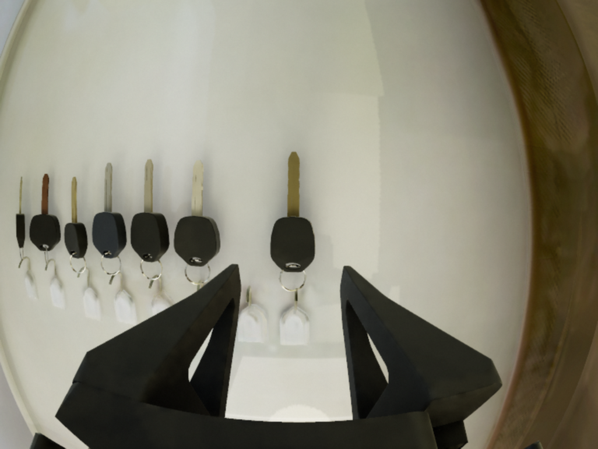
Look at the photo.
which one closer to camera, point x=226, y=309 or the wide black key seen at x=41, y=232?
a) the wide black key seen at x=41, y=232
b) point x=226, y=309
b

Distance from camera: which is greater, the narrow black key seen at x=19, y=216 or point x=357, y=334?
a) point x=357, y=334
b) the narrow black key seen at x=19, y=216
b

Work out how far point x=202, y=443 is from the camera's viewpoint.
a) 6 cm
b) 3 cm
b

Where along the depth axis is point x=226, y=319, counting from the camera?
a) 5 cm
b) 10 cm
b

